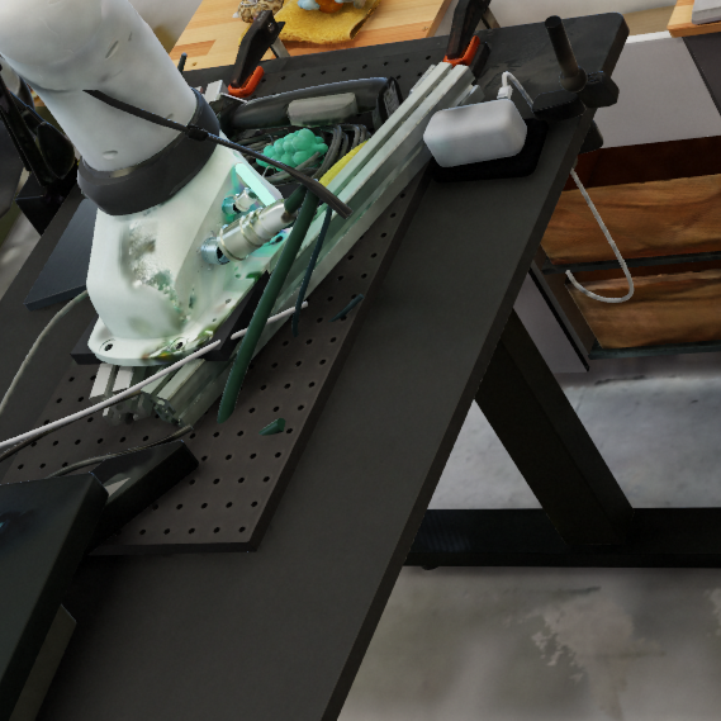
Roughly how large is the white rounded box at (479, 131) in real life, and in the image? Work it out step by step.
Real span ≈ 9.3 cm
Endpoints: (426, 141), (525, 124)
Apparent span = sqrt((525 - 426)^2 + (141 - 124)^2) = 100 px
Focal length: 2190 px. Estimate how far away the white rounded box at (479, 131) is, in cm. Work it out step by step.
Distance from the camera = focal length * real span / apparent span = 2190 * 9.3 / 100 = 203.7 cm
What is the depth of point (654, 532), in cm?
255.2
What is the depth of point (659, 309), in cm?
271.2
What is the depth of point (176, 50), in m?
2.75
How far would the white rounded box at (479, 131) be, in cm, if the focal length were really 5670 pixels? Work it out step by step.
Distance from the camera = focal length * real span / apparent span = 5670 * 9.3 / 100 = 527.3 cm
